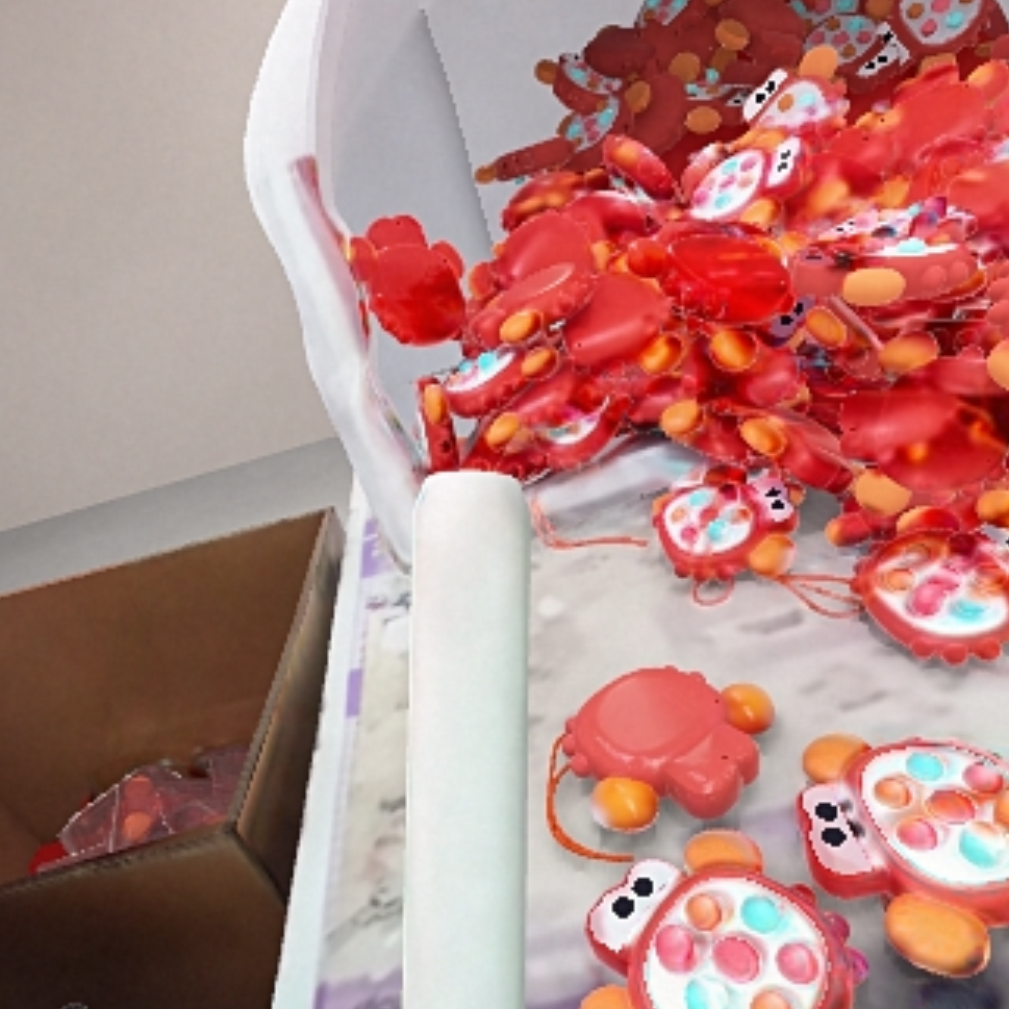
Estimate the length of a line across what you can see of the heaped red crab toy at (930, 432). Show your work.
Actual span ≈ 9.9 cm
Endpoints: (930, 334), (930, 493)
Span in pixels = 493 − 334 = 159 px
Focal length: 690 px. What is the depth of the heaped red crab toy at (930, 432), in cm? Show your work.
Depth = focal length × actual span / span in pixels = 690 × 9.9 / 159 = 43.0 cm
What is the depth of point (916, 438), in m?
0.436
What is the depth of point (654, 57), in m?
0.728
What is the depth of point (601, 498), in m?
0.615
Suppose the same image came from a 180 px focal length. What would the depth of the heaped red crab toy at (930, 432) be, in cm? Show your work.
Depth = focal length × actual span / span in pixels = 180 × 9.9 / 159 = 11.2 cm
